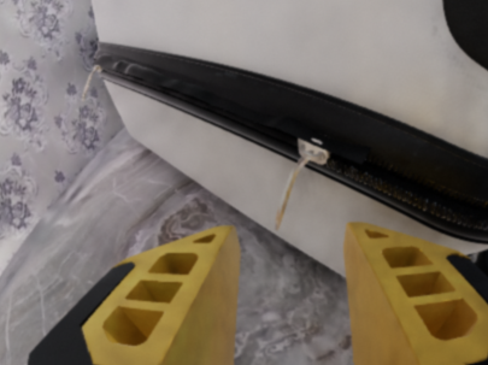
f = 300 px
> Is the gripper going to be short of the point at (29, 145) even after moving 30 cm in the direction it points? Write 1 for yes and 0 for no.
0
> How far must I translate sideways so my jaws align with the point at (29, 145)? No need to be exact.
Left 23 cm
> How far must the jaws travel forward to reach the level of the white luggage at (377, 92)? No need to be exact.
~1 cm
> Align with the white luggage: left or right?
Right
